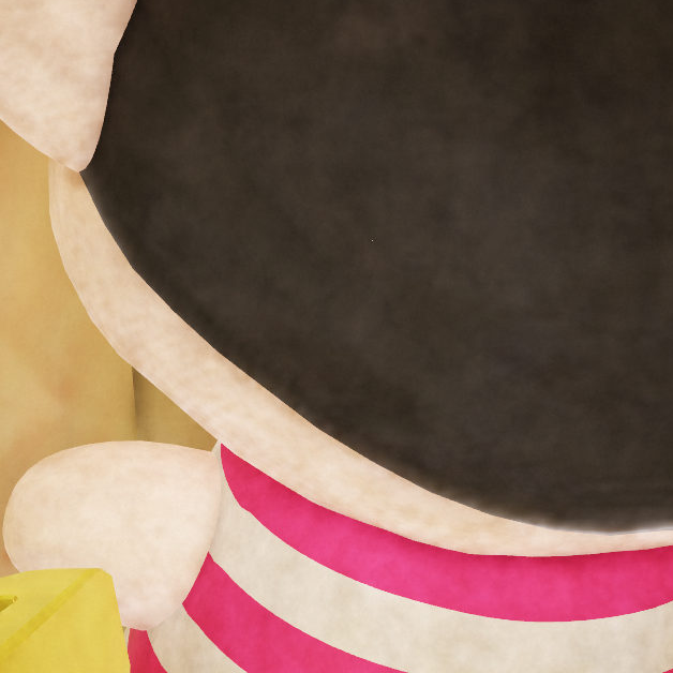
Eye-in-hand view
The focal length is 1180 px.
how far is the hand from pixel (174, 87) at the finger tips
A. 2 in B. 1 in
A
